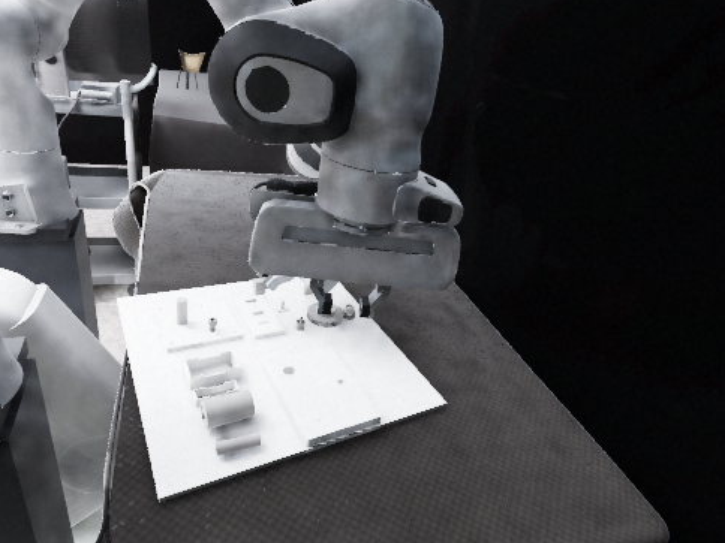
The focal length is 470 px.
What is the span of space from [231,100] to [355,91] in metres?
0.09

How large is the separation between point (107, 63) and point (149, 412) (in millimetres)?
1582

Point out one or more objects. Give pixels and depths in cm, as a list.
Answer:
- grey thin rod (234,445): 53.9 cm
- grey large cylinder (229,403): 56.7 cm

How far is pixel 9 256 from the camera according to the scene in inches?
35.15

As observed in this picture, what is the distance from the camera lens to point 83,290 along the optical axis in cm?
99.4

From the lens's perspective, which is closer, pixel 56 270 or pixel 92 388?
pixel 92 388

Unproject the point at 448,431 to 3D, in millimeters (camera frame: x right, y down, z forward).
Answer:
(115, 215, 639)

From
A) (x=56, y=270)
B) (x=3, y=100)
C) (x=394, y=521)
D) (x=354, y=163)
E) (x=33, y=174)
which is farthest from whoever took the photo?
(x=56, y=270)

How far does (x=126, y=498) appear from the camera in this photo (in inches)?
19.08

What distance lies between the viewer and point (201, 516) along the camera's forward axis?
0.48 metres

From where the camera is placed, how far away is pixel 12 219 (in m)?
0.87

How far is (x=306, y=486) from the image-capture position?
0.53 metres

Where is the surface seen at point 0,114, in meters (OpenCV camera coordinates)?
(-0.609, -0.265, 0.788)

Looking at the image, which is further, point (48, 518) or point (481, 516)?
point (48, 518)

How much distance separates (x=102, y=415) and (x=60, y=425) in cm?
6.8

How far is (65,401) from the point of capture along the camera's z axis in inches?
31.32

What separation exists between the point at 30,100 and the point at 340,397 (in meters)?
0.72

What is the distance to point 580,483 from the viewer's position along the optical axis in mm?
600
